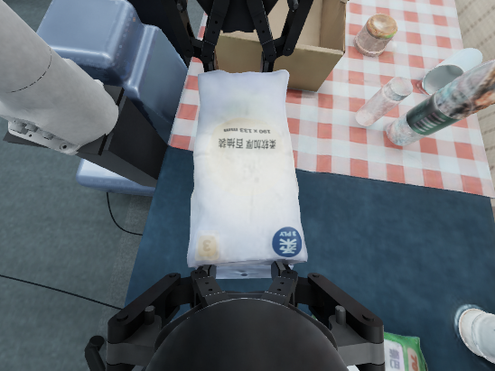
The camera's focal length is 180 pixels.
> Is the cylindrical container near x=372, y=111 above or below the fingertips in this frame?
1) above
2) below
1
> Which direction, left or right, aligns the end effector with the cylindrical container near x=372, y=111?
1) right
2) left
1
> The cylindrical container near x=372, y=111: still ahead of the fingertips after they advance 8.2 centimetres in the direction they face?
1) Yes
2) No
1
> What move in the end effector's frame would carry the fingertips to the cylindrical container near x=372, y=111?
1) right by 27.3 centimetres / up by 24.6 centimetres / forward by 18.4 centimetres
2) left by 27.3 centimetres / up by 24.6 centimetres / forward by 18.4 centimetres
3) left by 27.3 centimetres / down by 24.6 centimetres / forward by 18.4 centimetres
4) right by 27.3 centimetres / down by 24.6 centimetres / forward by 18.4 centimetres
1
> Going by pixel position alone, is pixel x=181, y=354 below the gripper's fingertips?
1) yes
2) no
1
